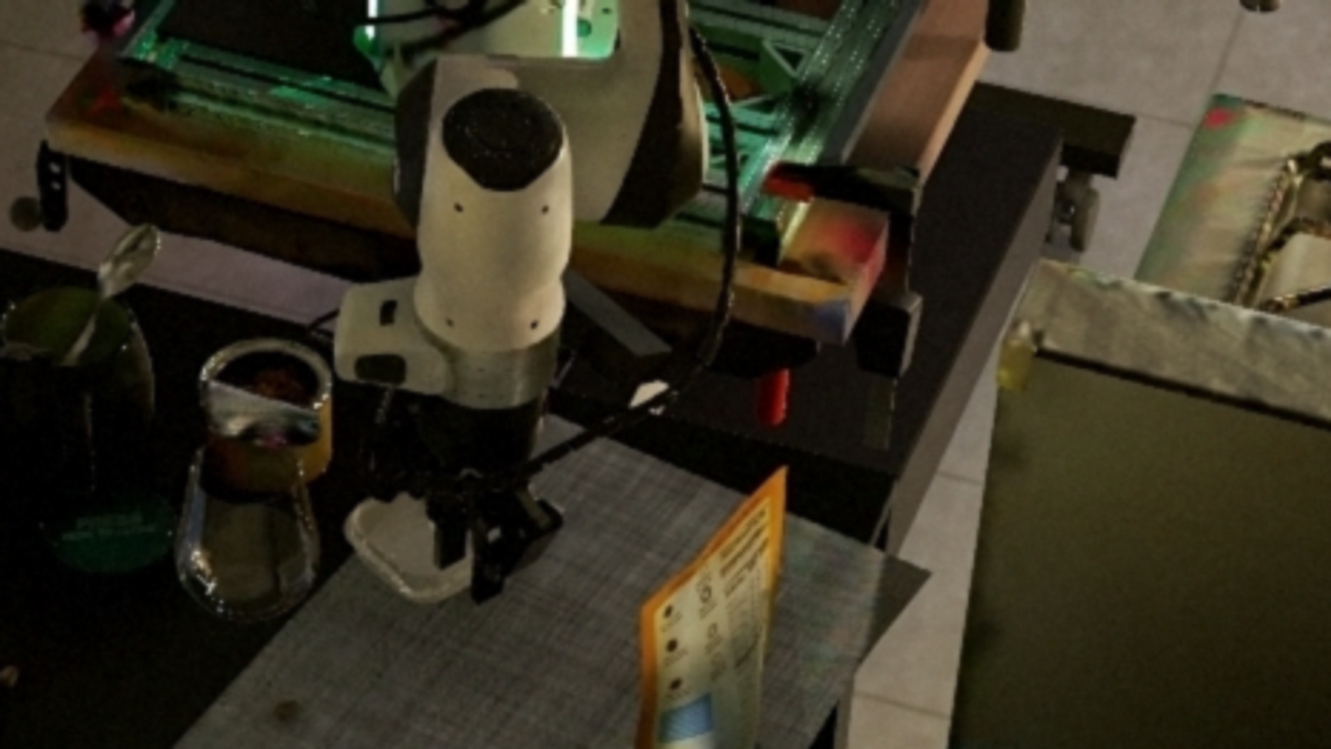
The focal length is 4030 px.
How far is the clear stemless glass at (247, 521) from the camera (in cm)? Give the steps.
True size ≈ 11.7 cm
Edge pixels: (247, 432), (247, 620)
Size in pixels = 620 − 432 = 188 px
Distance from the camera = focal length × true size / size in pixels = 4030 × 11.7 / 188 = 250.8 cm
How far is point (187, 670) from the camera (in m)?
2.498
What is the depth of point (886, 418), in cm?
292.9
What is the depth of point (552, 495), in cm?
262.1
